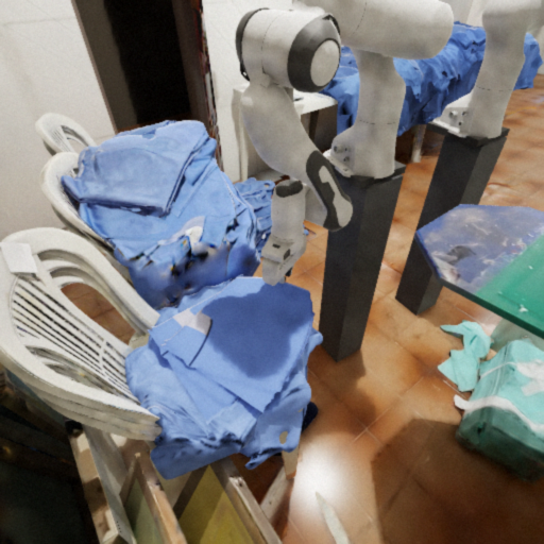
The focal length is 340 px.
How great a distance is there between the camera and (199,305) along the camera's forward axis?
979 mm

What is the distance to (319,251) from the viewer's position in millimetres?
2083

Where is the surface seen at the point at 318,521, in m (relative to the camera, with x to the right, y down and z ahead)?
(0.146, 0.786, 1.078)

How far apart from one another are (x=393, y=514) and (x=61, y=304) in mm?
1147

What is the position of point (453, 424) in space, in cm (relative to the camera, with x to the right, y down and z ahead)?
(68.4, 57.6, 128.9)

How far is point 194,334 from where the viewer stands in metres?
0.893

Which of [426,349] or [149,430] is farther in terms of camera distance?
[426,349]

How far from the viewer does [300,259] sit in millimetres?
2028

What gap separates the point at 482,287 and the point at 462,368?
984 millimetres

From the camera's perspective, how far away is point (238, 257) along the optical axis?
1.105m

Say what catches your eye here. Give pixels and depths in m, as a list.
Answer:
- white plastic chair (67, 165): 1.052 m
- folded blue shirts (264, 334): 0.887 m

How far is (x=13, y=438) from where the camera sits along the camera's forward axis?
0.976m

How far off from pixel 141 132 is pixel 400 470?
166.1 cm

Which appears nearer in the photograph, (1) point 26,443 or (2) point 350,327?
(1) point 26,443

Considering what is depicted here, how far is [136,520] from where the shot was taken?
0.737 meters

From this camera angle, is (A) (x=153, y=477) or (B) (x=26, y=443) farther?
(B) (x=26, y=443)

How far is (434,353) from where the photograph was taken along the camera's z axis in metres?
1.523

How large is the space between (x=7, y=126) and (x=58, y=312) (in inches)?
65.21
